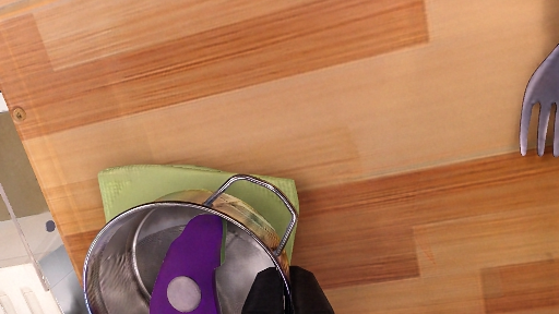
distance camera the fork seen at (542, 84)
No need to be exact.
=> It's about 16 centimeters away.
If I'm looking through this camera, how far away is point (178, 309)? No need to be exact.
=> Somewhere near 17 centimeters.
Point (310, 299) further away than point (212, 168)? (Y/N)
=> N
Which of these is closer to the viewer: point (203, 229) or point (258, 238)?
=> Point (258, 238) sits closer.
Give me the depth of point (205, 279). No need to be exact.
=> Close to 17 centimeters.
